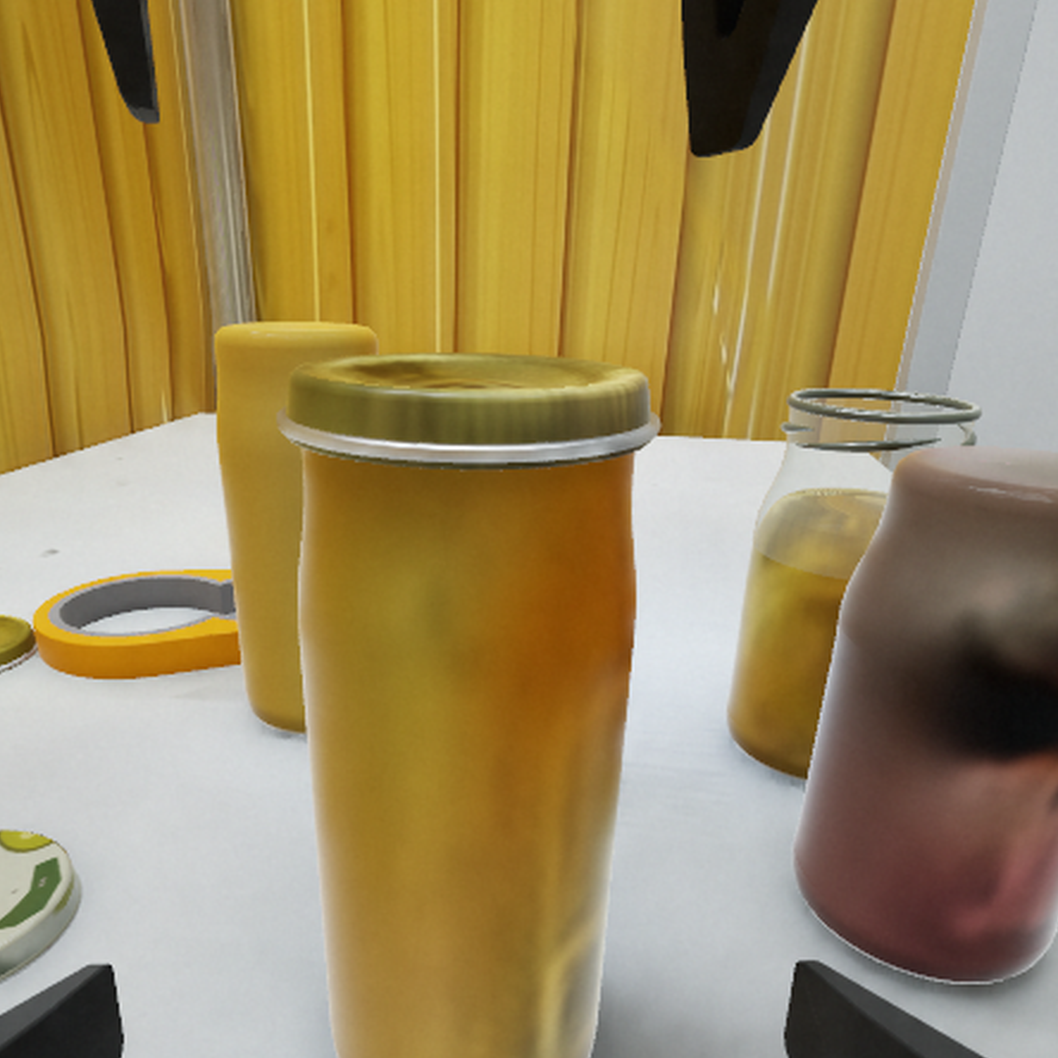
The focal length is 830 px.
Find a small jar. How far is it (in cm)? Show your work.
Location: (990, 744)
Opposite edges: (929, 978), (1036, 450)
Apparent size = sqrt((1036 - 929)^2 + (978 - 450)^2) = 539 px
True size: about 12.2 cm
Distance from the camera = focal length * true size / apparent size = 830 * 12.2 / 539 = 18.8 cm
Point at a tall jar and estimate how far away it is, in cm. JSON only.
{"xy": [430, 682], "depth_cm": 11.7}
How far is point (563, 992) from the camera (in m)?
0.148
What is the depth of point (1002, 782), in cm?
17.4
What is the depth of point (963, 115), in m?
0.743
